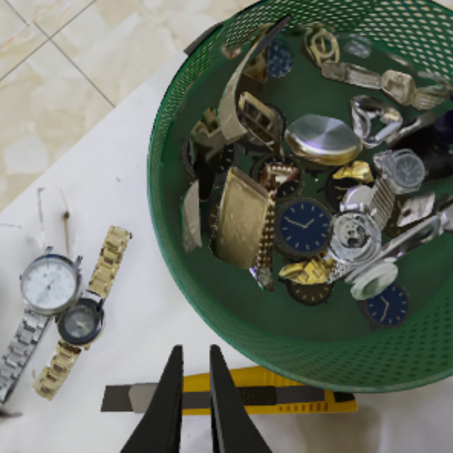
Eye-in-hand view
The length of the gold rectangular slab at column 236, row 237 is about 2.0 in.
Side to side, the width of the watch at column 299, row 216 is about 1.3 in.
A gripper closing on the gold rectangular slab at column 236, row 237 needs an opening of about 1.1 in.
